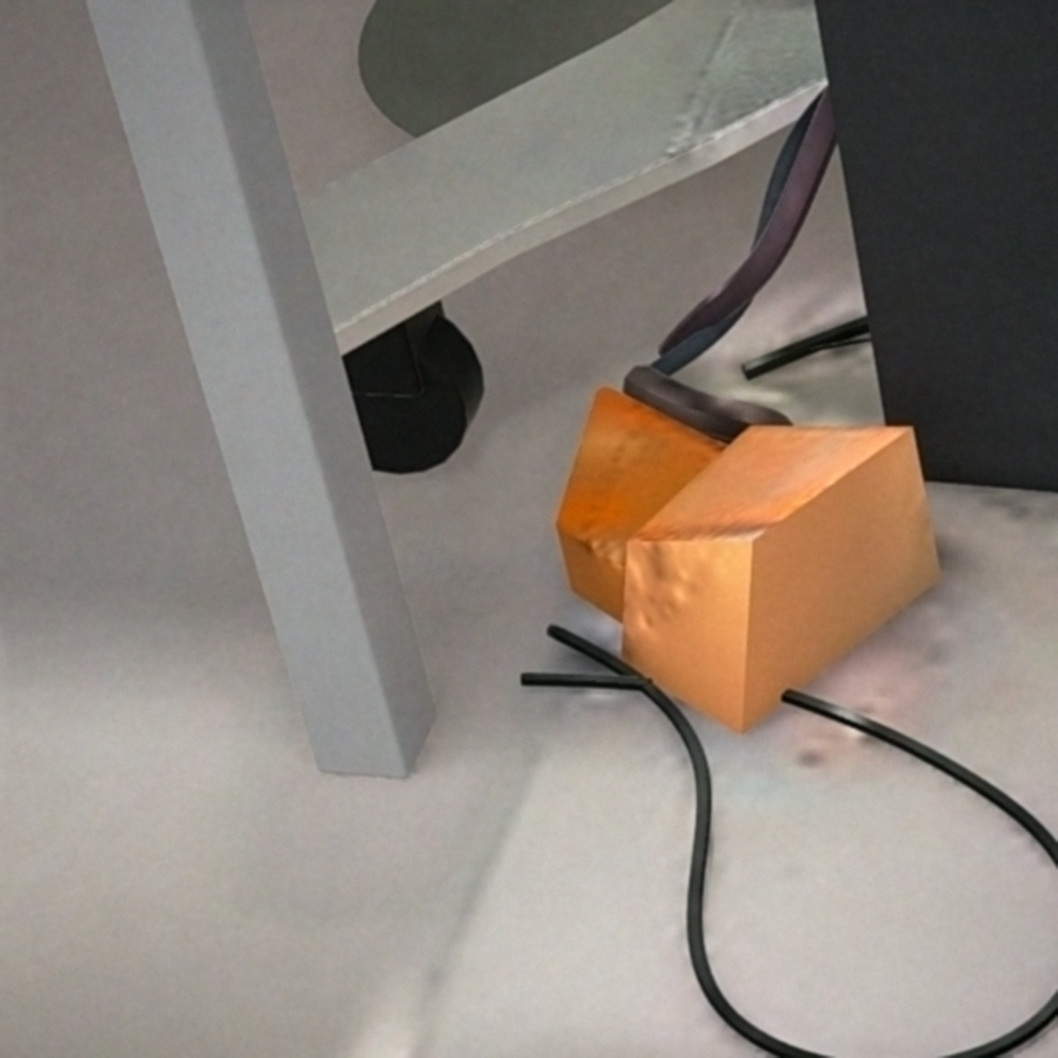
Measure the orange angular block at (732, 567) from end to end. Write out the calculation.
Actual size ≈ 14.8 cm
Edges: (560, 545), (920, 593)
Size in the image = sqrt((920 - 560)^2 + (593 - 545)^2) = 363 px
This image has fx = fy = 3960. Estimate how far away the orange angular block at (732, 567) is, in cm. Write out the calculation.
Depth = focal length * actual size / size in the image = 3960 * 14.8 / 363 = 161.5 cm
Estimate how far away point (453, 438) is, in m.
1.711
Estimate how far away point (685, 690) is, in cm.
158.2
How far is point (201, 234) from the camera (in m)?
1.423
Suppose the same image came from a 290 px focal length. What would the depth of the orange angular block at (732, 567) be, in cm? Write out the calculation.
Depth = focal length * actual size / size in the image = 290 * 14.8 / 363 = 11.8 cm
